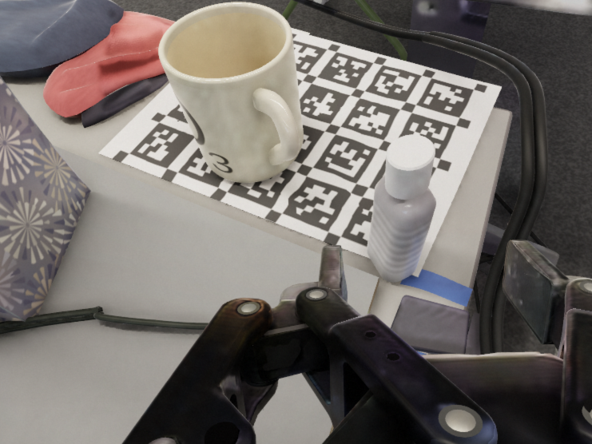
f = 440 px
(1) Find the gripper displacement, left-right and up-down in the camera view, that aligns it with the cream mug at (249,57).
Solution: left: 0.099 m and up: 0.078 m
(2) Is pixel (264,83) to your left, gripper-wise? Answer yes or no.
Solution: yes
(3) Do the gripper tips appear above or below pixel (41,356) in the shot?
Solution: above
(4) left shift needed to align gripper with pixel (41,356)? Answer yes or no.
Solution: yes
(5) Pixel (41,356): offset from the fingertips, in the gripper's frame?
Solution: left: 0.212 m, down: 0.092 m and forward: 0.063 m
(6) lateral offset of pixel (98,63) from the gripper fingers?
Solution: left: 0.244 m
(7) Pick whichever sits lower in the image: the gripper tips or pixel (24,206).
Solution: the gripper tips
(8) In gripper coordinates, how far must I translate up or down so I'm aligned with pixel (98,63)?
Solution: up: 0.074 m
